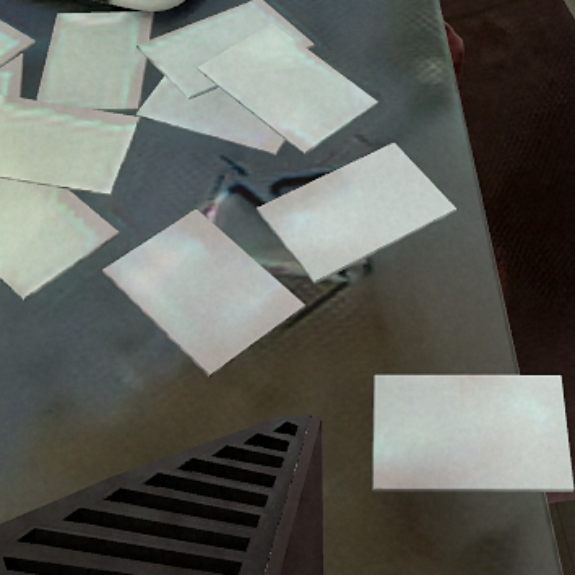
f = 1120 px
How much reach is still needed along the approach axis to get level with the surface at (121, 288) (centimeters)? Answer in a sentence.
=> The axial distance from the jaws to the surface at (121, 288) is 5.4 centimeters.
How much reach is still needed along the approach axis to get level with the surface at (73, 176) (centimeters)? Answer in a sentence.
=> The axial distance from the jaws to the surface at (73, 176) is 6.9 centimeters.
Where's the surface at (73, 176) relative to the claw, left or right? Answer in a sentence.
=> To bring the tool in line with the surface at (73, 176), nudge it left.
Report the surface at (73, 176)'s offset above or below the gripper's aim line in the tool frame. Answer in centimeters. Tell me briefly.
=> Move 3.6 centimeters up.
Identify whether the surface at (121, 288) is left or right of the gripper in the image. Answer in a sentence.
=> The lateral correction needed for the surface at (121, 288) is to the left.
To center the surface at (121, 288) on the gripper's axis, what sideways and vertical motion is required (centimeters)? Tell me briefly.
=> You'd move 5.2 centimeters to the left and 1.9 centimeters up.
